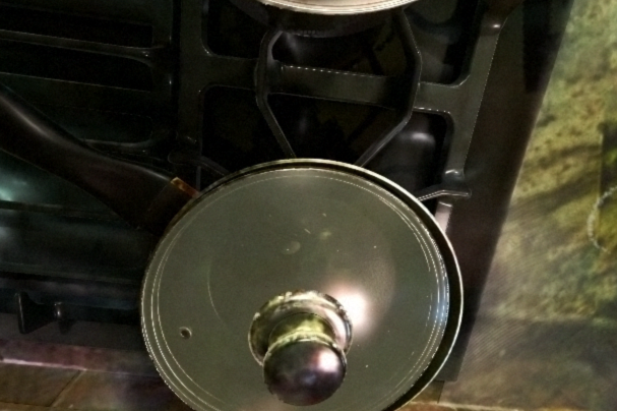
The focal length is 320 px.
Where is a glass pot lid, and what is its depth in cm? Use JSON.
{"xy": [322, 310], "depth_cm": 17.4}
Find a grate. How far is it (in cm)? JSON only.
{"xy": [194, 19], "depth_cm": 22.2}
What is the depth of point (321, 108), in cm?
26.4
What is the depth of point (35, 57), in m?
0.25
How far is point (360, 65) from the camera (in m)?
0.26
